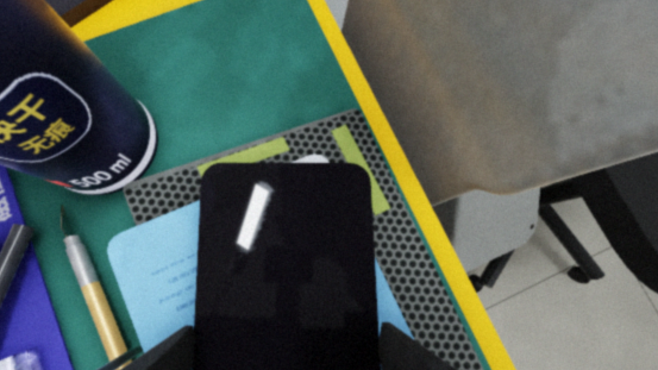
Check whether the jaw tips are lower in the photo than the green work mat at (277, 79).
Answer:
Yes.
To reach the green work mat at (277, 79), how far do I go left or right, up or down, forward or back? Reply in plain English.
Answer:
Move the gripper 0.7 centimeters to the left, 10.4 centimeters up and 10.4 centimeters forward.
